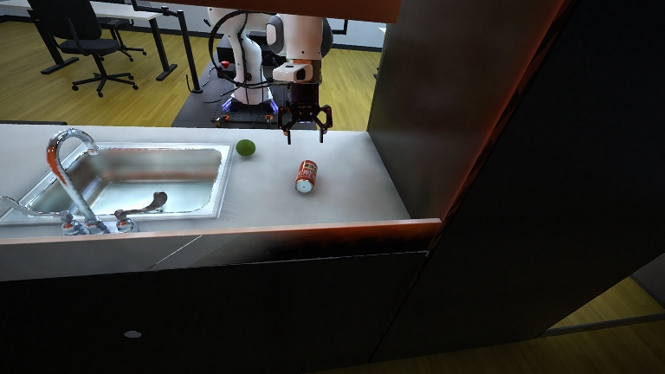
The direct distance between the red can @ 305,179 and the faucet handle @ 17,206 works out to 60.3 cm.
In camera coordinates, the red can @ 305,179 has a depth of 74.0 cm.
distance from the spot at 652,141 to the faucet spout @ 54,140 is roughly 112.5 cm
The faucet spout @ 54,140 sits 46.4 cm from the camera.
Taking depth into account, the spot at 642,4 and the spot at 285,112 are 62.9 cm apart.
